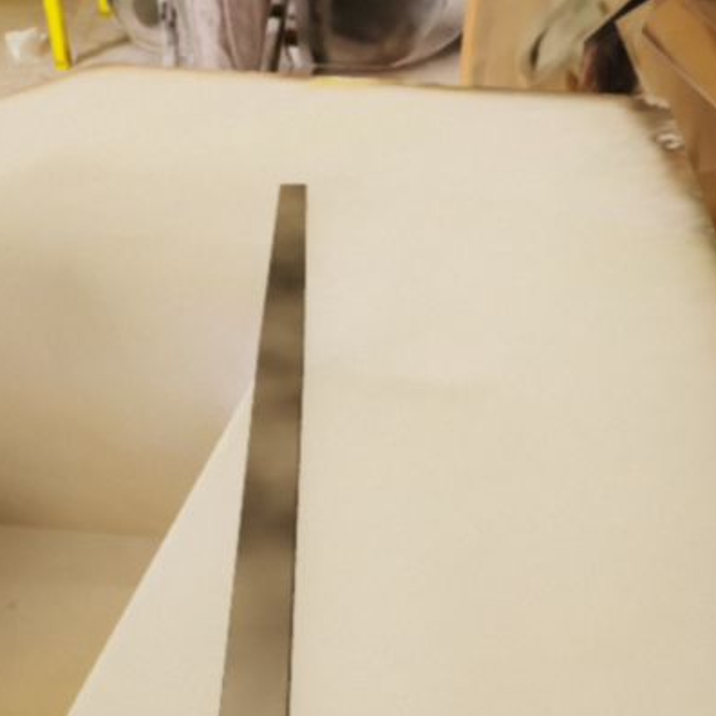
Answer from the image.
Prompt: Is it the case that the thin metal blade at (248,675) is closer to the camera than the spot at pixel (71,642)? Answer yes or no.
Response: Yes.

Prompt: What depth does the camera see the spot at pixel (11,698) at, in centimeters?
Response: 21 centimeters.

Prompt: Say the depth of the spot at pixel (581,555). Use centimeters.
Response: 14 centimeters.

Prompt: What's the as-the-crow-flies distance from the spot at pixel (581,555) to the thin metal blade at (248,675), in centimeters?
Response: 5 centimeters.

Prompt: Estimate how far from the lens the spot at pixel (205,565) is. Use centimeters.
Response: 13 centimeters.

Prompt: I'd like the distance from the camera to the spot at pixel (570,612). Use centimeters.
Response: 13 centimeters.

